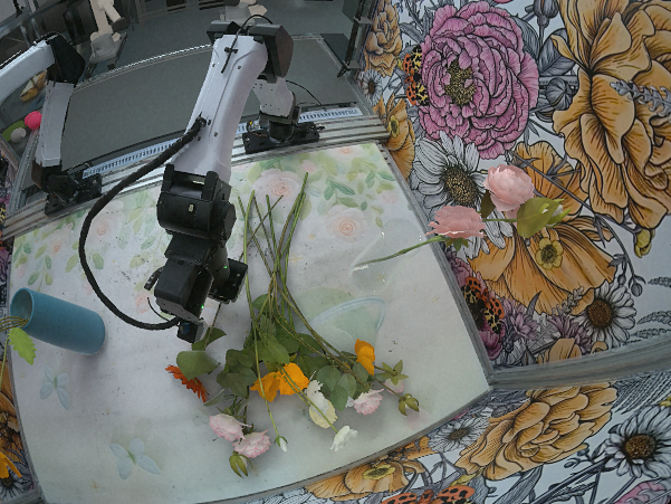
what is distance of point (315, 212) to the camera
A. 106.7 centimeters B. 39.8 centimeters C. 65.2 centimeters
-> C
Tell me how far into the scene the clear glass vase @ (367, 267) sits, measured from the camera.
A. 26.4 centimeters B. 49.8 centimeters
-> B
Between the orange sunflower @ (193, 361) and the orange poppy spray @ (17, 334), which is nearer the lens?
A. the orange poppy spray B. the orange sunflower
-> A
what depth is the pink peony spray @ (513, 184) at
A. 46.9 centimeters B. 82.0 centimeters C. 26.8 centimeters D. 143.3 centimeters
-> C
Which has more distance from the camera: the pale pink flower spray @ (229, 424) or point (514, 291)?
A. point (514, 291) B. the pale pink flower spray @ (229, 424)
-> A
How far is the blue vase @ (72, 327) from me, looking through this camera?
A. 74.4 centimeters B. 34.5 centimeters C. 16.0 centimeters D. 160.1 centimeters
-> B
